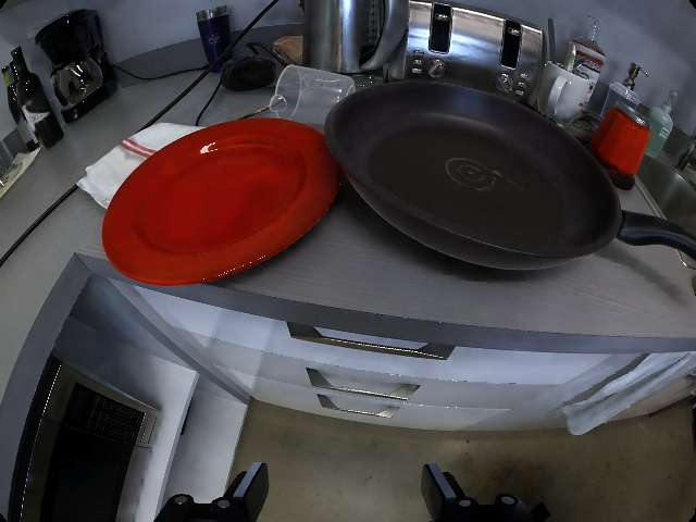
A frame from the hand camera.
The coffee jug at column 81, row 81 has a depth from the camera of 504 mm.
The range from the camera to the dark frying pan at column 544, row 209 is 265 mm.
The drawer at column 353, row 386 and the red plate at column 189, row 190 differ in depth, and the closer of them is the red plate.
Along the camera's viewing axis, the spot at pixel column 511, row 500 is 81 mm out.
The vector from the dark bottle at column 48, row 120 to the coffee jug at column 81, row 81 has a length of 199 mm.
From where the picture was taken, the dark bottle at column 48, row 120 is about 414 mm away.
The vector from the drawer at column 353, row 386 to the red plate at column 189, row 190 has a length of 405 mm.
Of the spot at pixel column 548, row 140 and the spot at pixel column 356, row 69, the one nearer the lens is the spot at pixel column 548, row 140.
